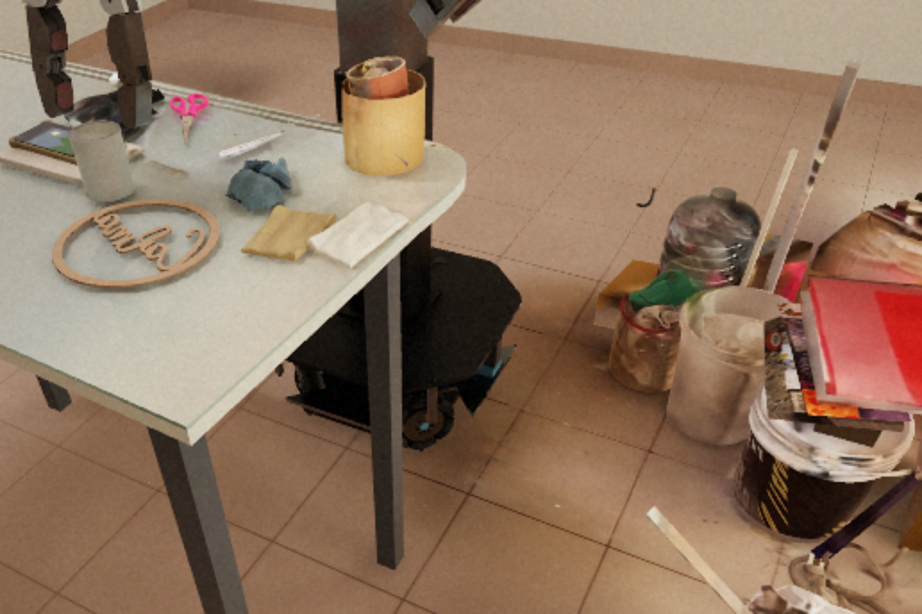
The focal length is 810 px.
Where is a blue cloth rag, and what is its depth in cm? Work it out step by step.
Pixel: (265, 181)
Endpoints: (228, 188), (292, 181)
Size in the image = sqrt((292 - 228)^2 + (188 - 181)^2) = 64 px
Real size ≈ 8.6 cm
Distance from the camera = focal length * real size / size in the image = 810 * 8.6 / 64 = 108.8 cm
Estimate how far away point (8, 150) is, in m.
1.169
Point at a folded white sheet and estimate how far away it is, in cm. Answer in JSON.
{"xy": [367, 216], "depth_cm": 99.3}
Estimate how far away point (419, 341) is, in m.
1.704
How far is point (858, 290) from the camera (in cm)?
154.3
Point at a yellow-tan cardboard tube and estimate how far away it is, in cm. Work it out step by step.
Pixel: (377, 120)
Endpoints: (343, 123), (425, 123)
Size in the image = 425 - 343 = 82 px
Real size ≈ 10.8 cm
Distance from the camera = focal length * real size / size in the image = 810 * 10.8 / 82 = 106.7 cm
